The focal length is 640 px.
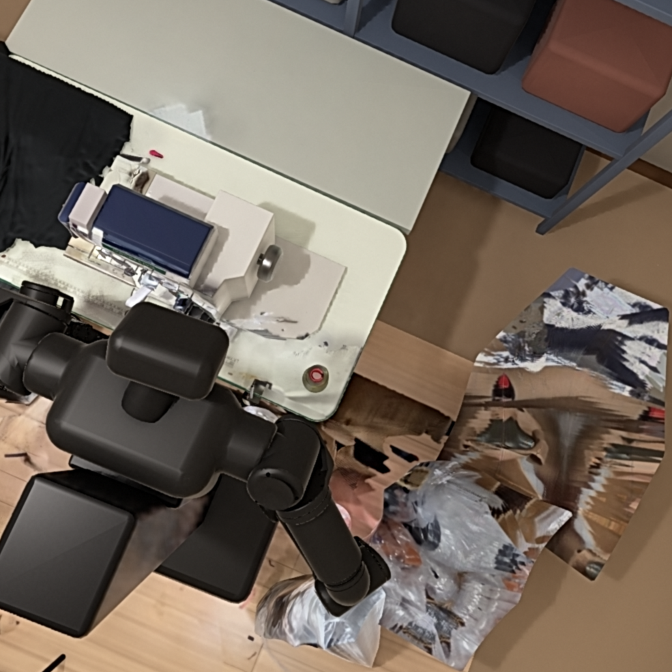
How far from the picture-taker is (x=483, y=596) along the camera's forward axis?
1841 mm

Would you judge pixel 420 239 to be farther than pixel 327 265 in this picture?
Yes

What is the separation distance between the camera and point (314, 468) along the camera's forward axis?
1.05 metres

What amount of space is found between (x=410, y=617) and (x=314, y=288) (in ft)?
3.23

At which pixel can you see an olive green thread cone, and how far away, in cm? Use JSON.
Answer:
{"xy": [309, 384], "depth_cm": 149.5}

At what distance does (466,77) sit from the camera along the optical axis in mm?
1835

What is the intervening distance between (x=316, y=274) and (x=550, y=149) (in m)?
1.10

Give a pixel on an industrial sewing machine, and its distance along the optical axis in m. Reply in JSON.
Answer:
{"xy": [189, 235], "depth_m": 1.319}

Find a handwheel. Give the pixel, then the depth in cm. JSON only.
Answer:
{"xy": [267, 264], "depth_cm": 144.7}

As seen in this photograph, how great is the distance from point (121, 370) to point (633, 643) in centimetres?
217.6

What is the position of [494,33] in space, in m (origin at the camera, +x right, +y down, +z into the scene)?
(0.415, -0.794, 1.667)

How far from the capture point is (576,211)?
249.7cm

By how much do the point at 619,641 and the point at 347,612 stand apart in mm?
1166

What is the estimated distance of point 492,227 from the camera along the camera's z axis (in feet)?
8.05

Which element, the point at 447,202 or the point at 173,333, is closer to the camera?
the point at 173,333

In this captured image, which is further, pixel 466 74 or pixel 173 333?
pixel 466 74

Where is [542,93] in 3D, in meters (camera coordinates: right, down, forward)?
(0.587, -0.688, 1.804)

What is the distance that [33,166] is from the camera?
1592 millimetres

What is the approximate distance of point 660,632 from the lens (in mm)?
2244

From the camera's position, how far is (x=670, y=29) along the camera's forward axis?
5.459 ft
